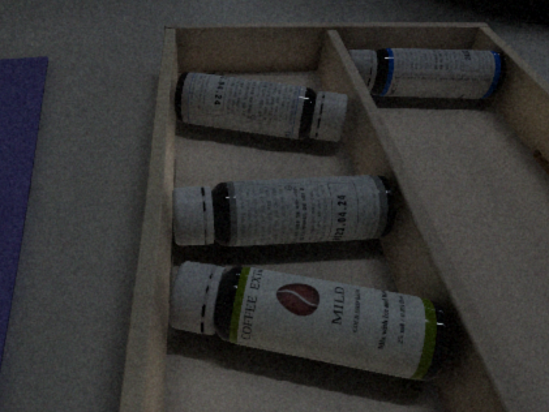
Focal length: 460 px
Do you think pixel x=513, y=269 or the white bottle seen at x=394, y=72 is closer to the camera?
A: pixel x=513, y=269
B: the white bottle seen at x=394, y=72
A
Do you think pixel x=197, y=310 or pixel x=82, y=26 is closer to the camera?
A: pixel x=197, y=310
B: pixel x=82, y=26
A
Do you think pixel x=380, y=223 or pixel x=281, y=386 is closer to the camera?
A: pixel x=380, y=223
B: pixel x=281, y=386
B
